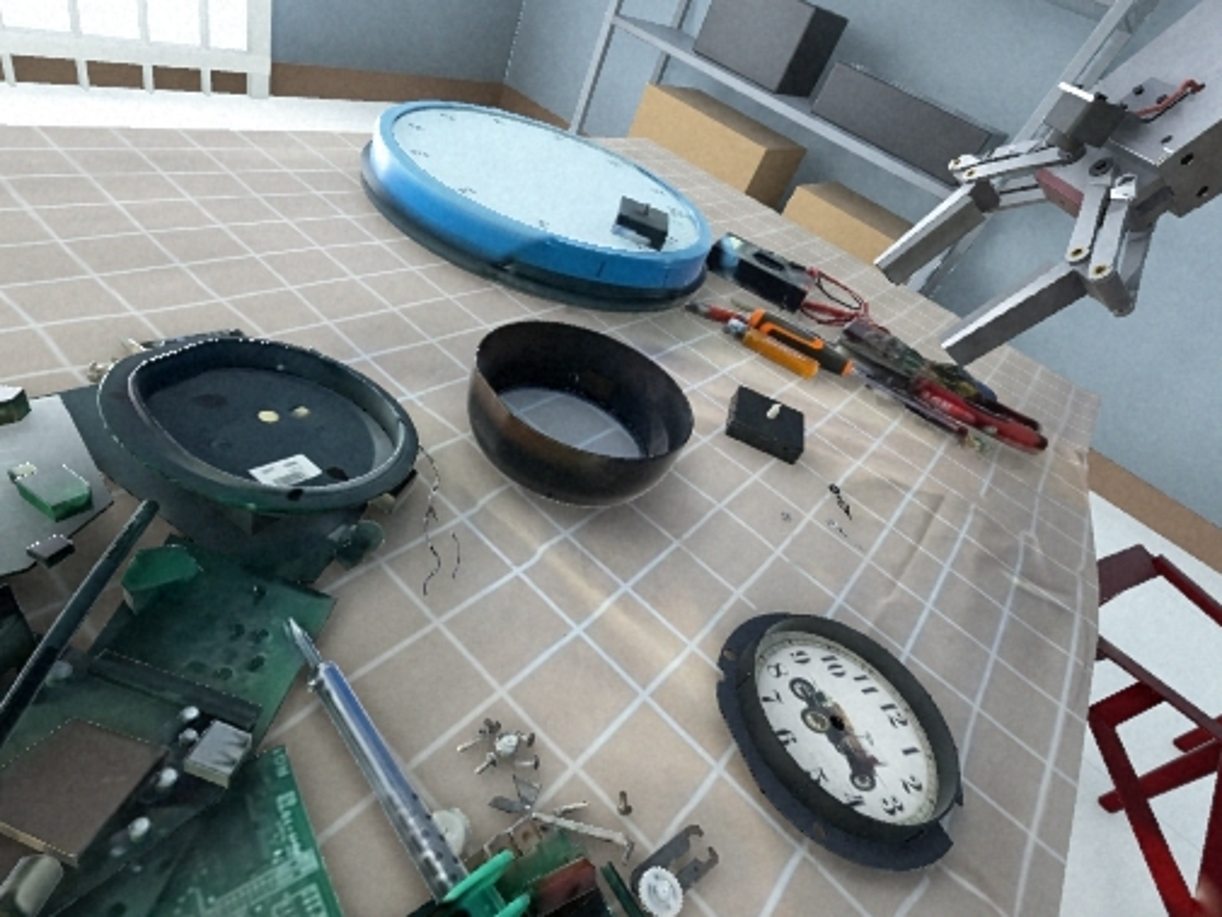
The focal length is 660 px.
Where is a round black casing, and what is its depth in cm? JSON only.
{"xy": [545, 424], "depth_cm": 41.7}
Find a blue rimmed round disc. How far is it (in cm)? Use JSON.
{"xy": [487, 175], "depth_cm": 59.7}
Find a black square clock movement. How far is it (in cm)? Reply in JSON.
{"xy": [780, 429], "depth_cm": 48.2}
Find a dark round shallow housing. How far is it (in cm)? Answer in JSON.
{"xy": [226, 402], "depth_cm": 31.4}
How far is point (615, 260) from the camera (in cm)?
54.3
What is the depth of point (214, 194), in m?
0.509
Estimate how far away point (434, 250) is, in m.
0.544
